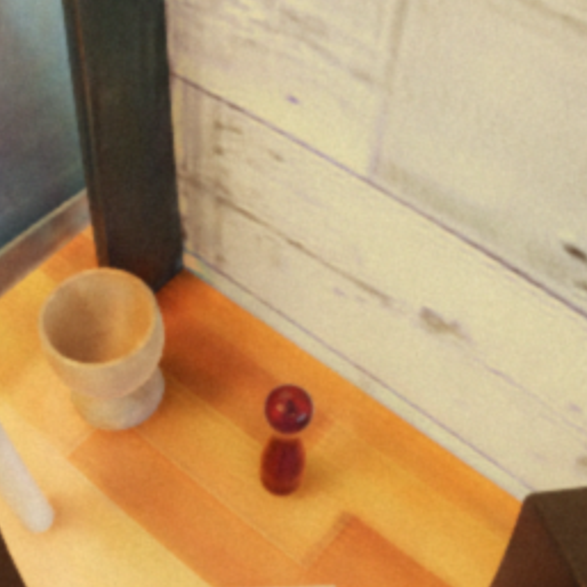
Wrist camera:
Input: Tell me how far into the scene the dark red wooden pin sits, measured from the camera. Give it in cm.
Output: 25.6 cm
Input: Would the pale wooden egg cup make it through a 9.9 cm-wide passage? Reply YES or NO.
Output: YES
